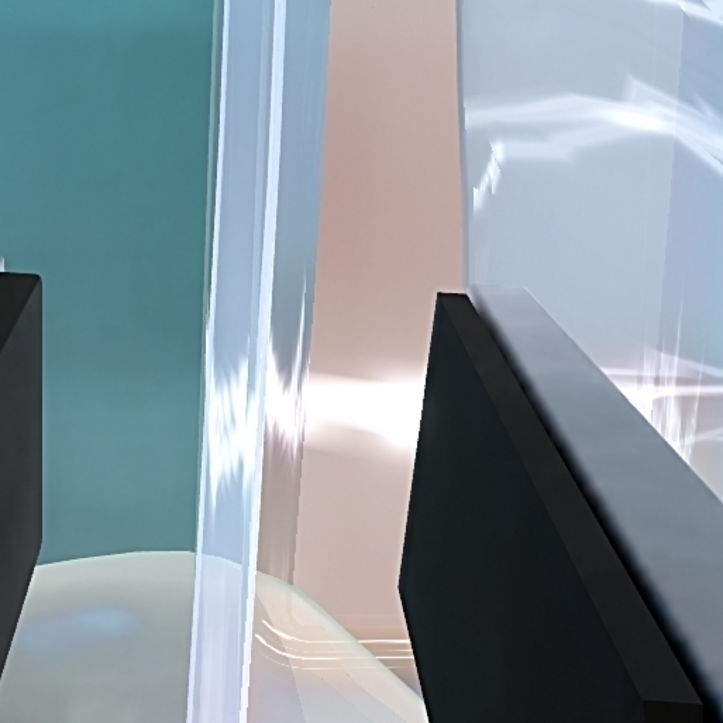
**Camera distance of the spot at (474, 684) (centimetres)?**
5.9 cm

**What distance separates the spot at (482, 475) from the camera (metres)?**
0.059 m

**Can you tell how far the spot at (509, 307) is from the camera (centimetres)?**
7.1 cm

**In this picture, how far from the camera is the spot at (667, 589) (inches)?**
1.7 in

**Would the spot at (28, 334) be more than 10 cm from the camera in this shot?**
no

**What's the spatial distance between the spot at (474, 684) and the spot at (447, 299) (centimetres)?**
2.4 cm

